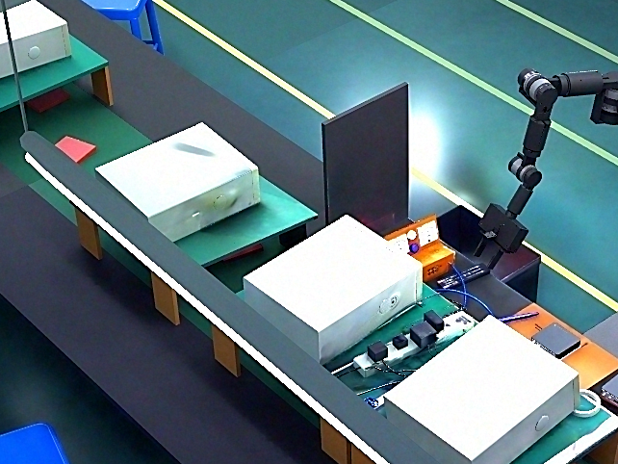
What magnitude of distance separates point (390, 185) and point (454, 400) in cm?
117.7

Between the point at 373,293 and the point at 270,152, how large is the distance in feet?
4.18

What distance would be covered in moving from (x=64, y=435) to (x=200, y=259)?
3.436 ft

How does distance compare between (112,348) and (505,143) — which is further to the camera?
(505,143)

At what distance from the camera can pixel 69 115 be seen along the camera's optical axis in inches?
224.63

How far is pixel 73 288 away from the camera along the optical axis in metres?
4.91

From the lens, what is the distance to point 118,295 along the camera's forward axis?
4.88 meters

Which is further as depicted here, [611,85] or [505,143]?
[505,143]

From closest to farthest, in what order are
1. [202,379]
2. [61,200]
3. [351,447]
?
[351,447], [202,379], [61,200]

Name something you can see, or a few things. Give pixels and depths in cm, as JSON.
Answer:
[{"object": "black power adapters", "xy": [432, 326], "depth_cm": 433.9}, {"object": "white box", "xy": [336, 302], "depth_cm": 428.8}]

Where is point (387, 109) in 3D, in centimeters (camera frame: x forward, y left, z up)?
(481.0, -24.3, 38.0)

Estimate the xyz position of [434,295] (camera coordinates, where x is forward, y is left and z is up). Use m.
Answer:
(4.521, -0.367, -0.184)

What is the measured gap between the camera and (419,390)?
4.02 meters

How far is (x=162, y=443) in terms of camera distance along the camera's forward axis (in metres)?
4.36

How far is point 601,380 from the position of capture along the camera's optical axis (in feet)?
14.69

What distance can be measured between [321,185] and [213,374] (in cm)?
98.5

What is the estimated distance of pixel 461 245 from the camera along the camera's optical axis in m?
5.75

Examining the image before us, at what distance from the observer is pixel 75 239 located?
5.12 m
